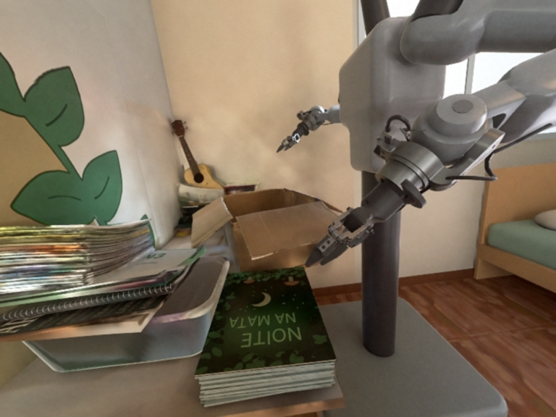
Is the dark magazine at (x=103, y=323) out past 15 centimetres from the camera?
yes
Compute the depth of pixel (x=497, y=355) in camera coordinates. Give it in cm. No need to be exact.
106
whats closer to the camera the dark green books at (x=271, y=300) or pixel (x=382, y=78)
dark green books at (x=271, y=300)
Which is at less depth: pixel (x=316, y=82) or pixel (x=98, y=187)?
pixel (x=98, y=187)
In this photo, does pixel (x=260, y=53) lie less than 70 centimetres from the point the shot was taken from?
no
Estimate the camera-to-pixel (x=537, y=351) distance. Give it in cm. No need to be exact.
106
